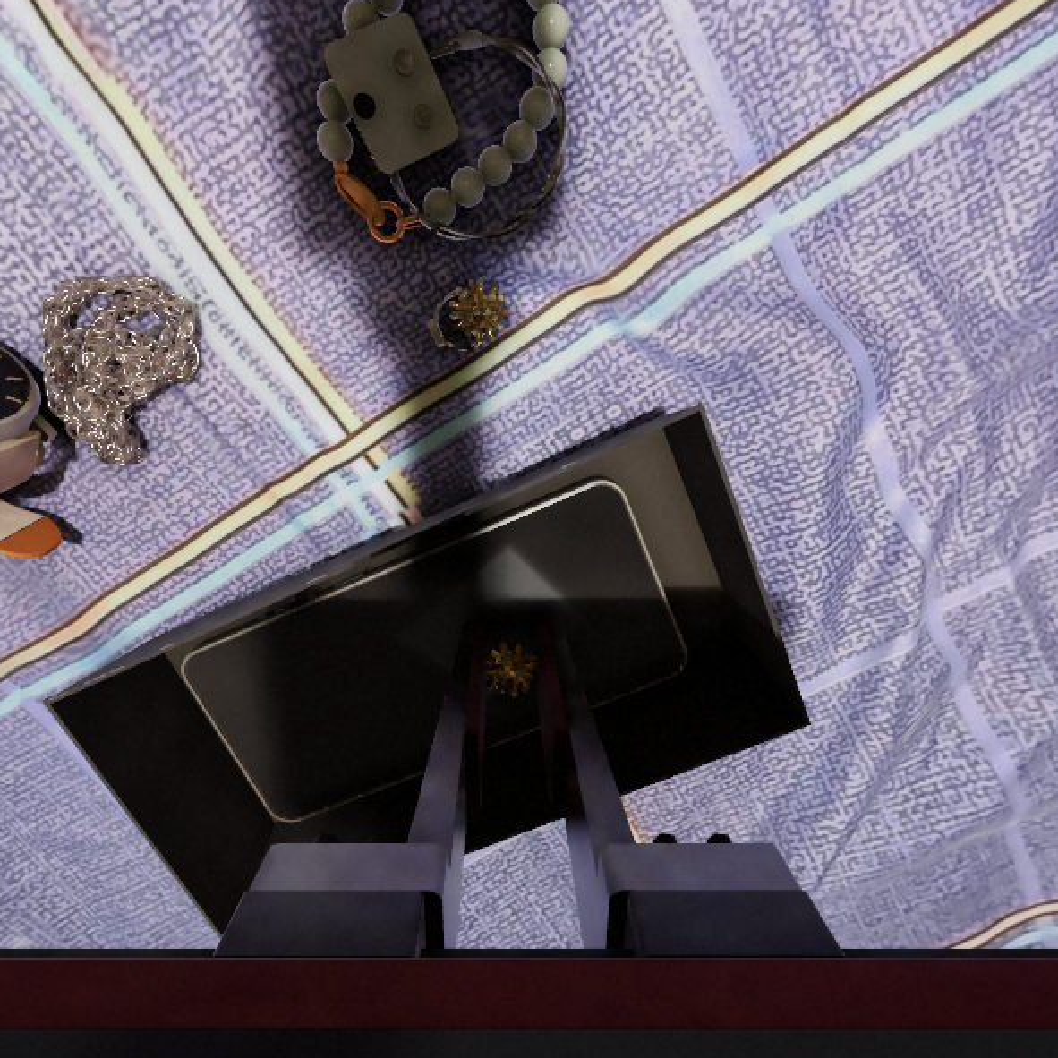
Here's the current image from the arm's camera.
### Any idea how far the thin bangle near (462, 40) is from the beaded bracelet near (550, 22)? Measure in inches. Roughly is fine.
About 1 in.

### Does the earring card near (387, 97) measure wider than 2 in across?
No

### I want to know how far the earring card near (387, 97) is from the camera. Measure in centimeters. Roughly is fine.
It's about 12 cm away.

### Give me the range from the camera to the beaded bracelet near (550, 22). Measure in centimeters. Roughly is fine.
Close to 11 cm.

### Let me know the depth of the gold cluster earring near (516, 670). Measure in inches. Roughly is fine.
Roughly 5 in.

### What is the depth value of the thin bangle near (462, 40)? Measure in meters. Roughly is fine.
Approximately 0.12 m.

